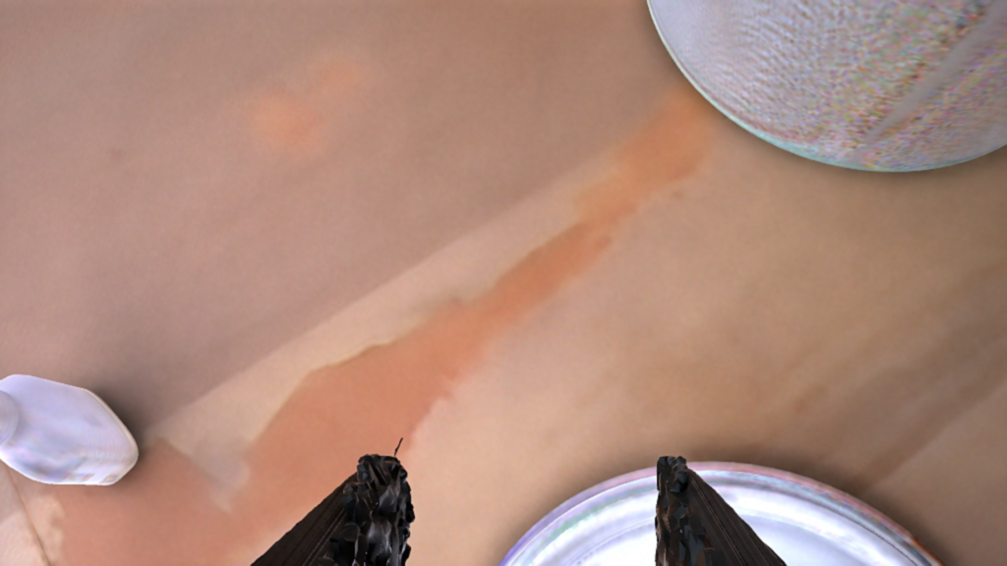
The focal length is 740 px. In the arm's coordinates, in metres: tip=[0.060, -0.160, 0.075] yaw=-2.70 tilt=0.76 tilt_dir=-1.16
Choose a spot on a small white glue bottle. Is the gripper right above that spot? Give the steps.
Small white glue bottle: at (71, 417)
Going straight down, the gripper lands at: (525, 486)
Error right in the picture ~ -0.135 m
Error up in the picture ~ 0.017 m
Picture right, in the arm's axes = (cos(yaw), sin(yaw)) = (cos(-2.70), sin(-2.70)) = (-0.904, -0.427)
Picture up, in the arm's axes = (-sin(yaw), cos(yaw)) = (0.427, -0.904)
Move = error right * picture right + error up * picture up = -0.135 * (-0.904, -0.427) + 0.017 * (0.427, -0.904) = (0.129, 0.042) m
Target = tip + move = (0.060, -0.160) + (0.129, 0.042) = (0.189, -0.118) m
Length of the move = sqrt(0.129**2 + 0.042**2) = 0.136 m
Lined up (within 0.02 m)? 0.136 >= 0.02, so no
